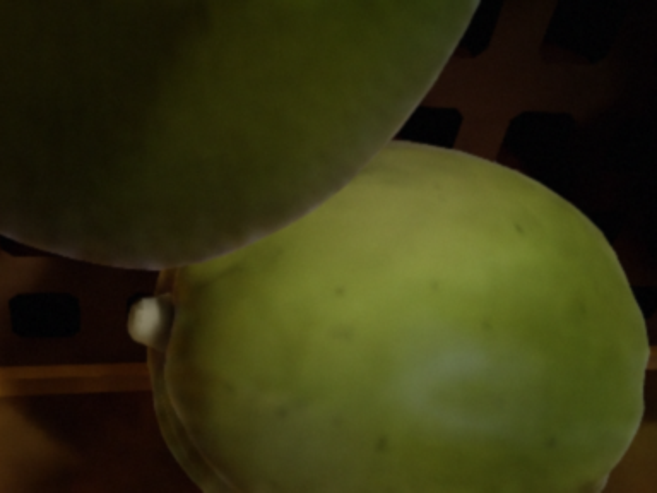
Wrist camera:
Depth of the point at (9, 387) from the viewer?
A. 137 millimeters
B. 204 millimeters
A. 137 millimeters
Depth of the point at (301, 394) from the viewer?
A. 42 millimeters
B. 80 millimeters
B. 80 millimeters
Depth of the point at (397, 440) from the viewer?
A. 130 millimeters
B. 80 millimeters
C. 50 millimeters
B. 80 millimeters
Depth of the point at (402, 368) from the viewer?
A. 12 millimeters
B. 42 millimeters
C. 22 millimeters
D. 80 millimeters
D. 80 millimeters
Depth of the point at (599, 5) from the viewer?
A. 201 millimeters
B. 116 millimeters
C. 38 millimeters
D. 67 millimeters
B. 116 millimeters
